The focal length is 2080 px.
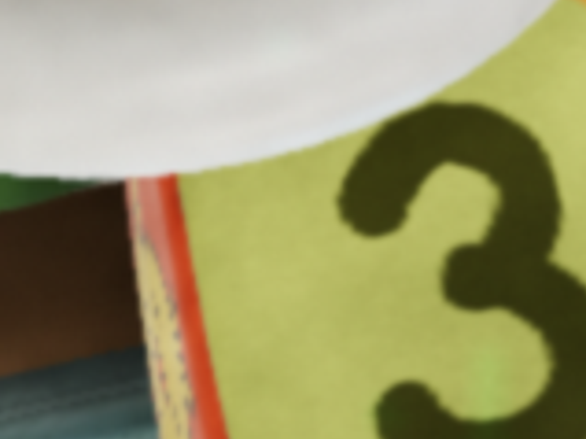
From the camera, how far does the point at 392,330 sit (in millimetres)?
220

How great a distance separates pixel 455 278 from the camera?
0.222 m

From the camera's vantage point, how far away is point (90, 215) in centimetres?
31.2

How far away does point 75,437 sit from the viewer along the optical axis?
30.5 cm

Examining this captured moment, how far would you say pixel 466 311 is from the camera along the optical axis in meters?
0.221

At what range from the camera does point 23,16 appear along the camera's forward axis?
0.598ft

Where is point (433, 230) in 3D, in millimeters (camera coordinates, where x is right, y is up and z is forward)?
(15, -1, 222)

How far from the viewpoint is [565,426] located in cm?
22.1

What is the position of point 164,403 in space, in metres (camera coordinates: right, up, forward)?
(-0.016, -0.023, 0.258)

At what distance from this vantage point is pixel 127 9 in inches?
7.15

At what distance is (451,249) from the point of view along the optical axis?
0.222 meters
